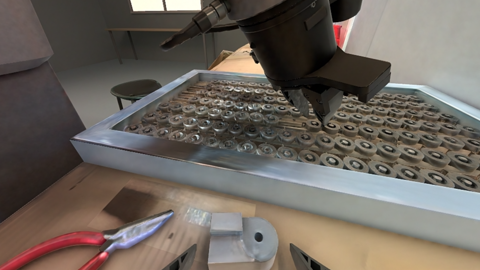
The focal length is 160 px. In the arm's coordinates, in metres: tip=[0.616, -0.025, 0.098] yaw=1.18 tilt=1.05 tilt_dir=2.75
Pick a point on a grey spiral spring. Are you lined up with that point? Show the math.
Grey spiral spring: pixel (452, 144)
Going straight down, the gripper lands at: (242, 256)
Offset right in the image ≈ 0.243 m
Offset up in the image ≈ 0.092 m
Image right, in the arm's axes = (cos(yaw), sin(yaw)) = (cos(1.18), sin(1.18)) = (0.381, 0.925)
Image up, in the arm's axes = (-sin(yaw), cos(yaw)) = (-0.925, 0.381)
Move = offset right * image right + offset up * image up = 0.243 * (0.381, 0.925) + 0.092 * (-0.925, 0.381) = (0.007, 0.260) m
Goal = tip + move = (0.616, -0.025) + (0.007, 0.260) = (0.623, 0.235) m
Length of the move = sqrt(0.007^2 + 0.260^2) = 0.260 m
Lined up (within 0.02 m)? 0.260 >= 0.02, so no
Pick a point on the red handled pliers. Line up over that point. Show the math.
Red handled pliers: pixel (139, 229)
Going straight down, the gripper lands at: (242, 256)
Offset right in the image ≈ -0.081 m
Offset up in the image ≈ 0.014 m
Image right, in the arm's axes = (cos(yaw), sin(yaw)) = (cos(1.18), sin(1.18)) = (0.381, 0.925)
Image up, in the arm's axes = (-sin(yaw), cos(yaw)) = (-0.925, 0.381)
Move = offset right * image right + offset up * image up = -0.081 * (0.381, 0.925) + 0.014 * (-0.925, 0.381) = (-0.044, -0.070) m
Goal = tip + move = (0.616, -0.025) + (-0.044, -0.070) = (0.572, -0.095) m
Length of the move = sqrt((-0.044)^2 + (-0.070)^2) = 0.083 m
Already lined up (within 0.02 m)? 0.083 >= 0.02, so no
